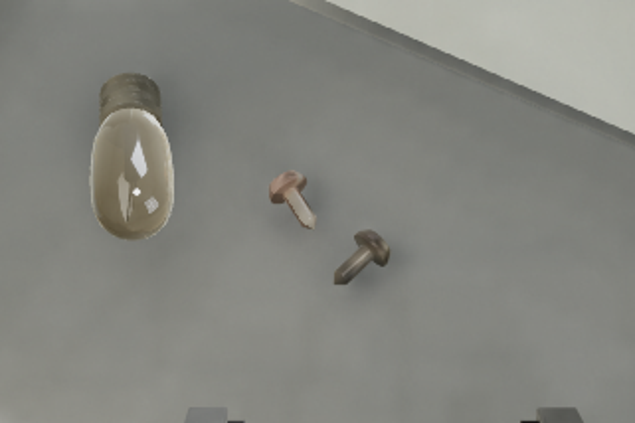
width of the lamp bulb:
0.017 m
the lamp bulb distance from lens:
0.310 m
depth to the small screw at [364, 255]:
0.296 m
